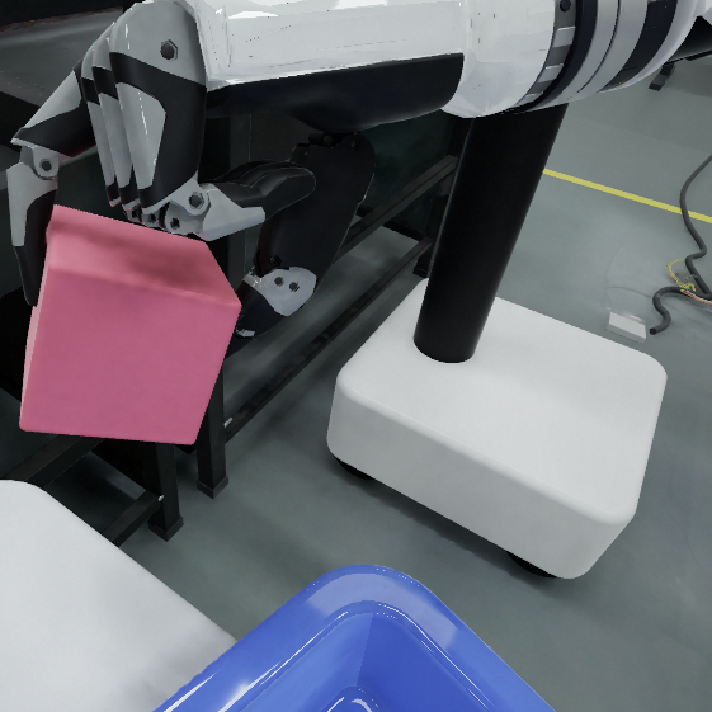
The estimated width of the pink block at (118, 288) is 0.06 metres.
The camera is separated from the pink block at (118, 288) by 0.17 metres.
